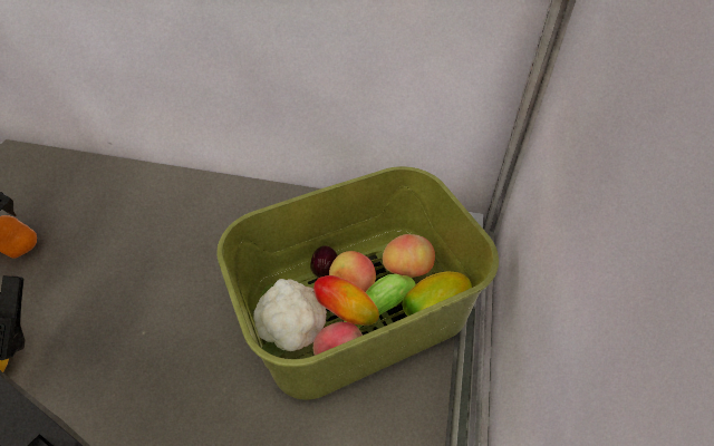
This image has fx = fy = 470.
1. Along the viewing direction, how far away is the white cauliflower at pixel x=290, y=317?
68.8 cm
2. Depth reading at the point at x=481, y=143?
85.6 cm
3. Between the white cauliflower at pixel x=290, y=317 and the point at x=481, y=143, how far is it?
46.0 cm
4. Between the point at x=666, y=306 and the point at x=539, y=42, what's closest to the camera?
the point at x=666, y=306
